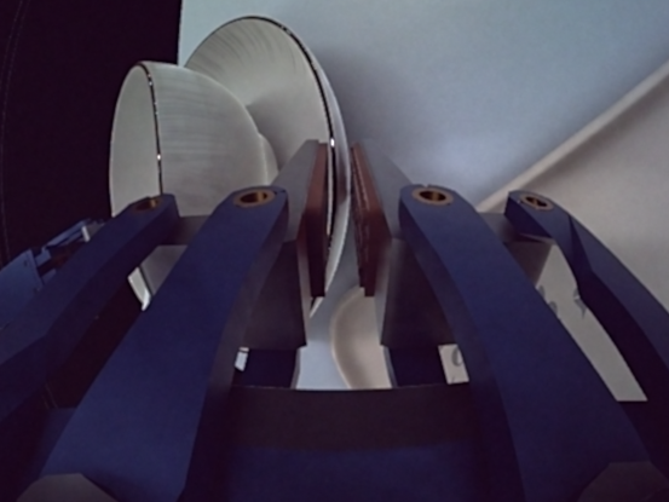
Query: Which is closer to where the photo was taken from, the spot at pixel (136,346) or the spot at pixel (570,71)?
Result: In this photo, of the spot at pixel (136,346) and the spot at pixel (570,71), the one closer to the camera is the spot at pixel (136,346).
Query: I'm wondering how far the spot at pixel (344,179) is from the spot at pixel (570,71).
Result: The estimated distance from the spot at pixel (344,179) to the spot at pixel (570,71) is 9.7 centimeters.
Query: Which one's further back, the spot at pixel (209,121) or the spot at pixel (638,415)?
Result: Of the spot at pixel (209,121) and the spot at pixel (638,415), the more distant from the viewpoint is the spot at pixel (209,121).
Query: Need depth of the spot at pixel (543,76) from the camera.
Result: The spot at pixel (543,76) is at a depth of 8.3 centimeters.
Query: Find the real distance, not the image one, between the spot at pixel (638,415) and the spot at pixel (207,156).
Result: Taking depth into account, the spot at pixel (638,415) and the spot at pixel (207,156) are 10.9 centimeters apart.
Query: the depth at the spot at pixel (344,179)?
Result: By my estimate, the spot at pixel (344,179) is 9.6 centimeters from the camera.
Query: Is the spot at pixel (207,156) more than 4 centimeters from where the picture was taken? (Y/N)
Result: Y
